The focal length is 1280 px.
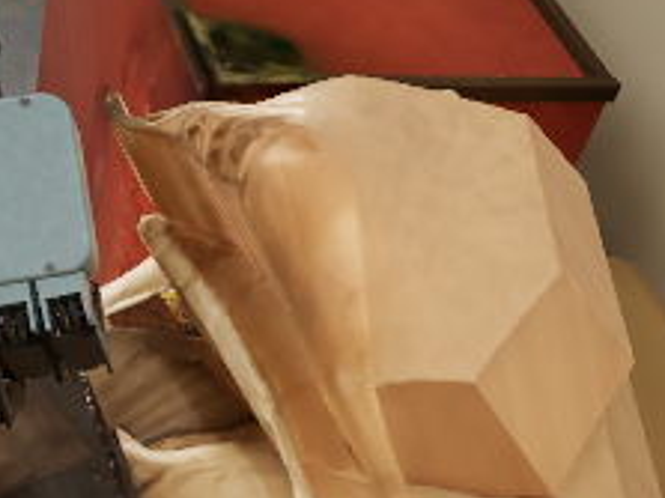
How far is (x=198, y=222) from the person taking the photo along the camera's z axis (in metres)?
1.083

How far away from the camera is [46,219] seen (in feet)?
1.969

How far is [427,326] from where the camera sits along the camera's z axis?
0.855 metres

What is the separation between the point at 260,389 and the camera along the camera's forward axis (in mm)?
984

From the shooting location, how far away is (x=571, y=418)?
0.915m

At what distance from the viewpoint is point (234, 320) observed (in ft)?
3.420

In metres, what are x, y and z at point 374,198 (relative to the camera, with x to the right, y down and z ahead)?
(0.030, -0.035, 0.911)

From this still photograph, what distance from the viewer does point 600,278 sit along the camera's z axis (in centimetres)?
102.5

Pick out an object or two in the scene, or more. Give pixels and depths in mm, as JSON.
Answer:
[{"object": "tan angular block", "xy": [383, 287], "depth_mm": 874}]

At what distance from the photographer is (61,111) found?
616mm
